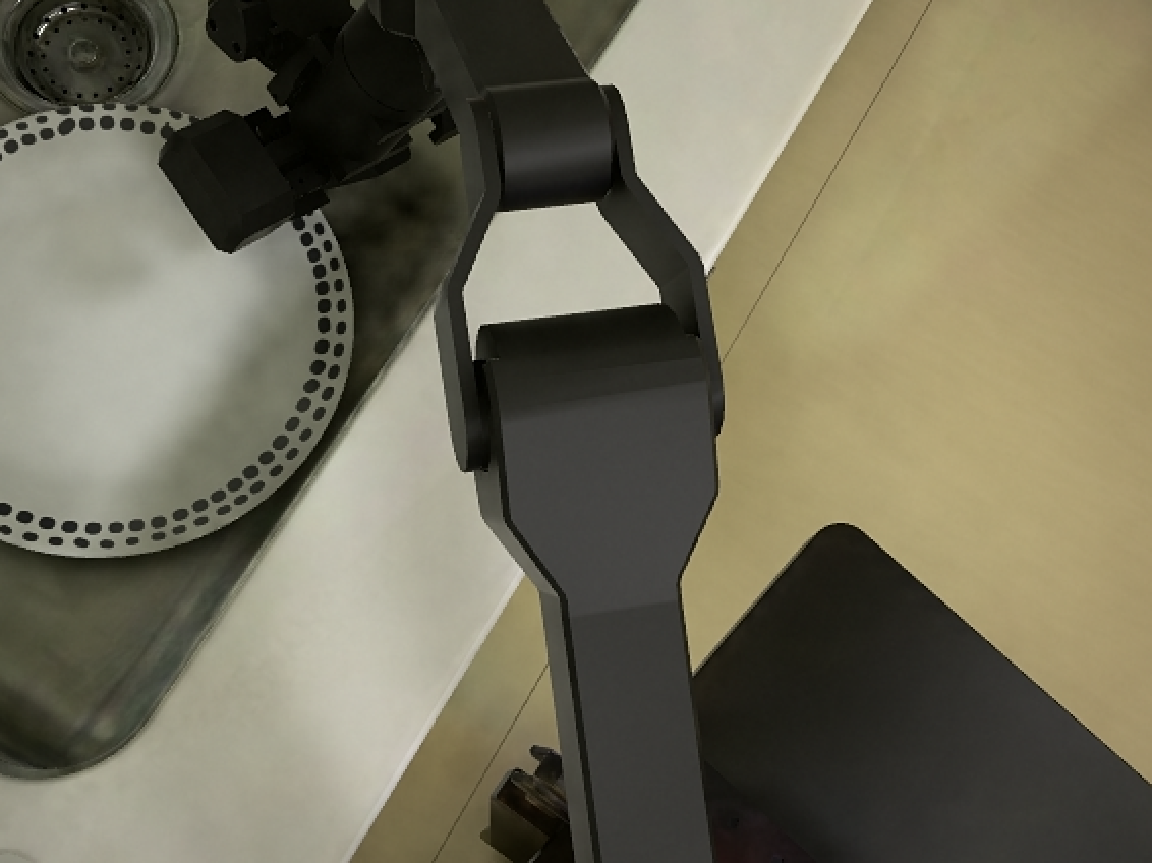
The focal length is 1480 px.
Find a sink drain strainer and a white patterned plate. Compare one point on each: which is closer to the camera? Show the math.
Sink drain strainer: at (96, 47), depth ≈ 89.1 cm
White patterned plate: at (137, 406), depth ≈ 80.1 cm
Compare the depths: 80.1 < 89.1
Answer: white patterned plate
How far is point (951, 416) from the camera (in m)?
1.618
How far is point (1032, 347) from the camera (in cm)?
165.5
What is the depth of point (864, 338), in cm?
163.7
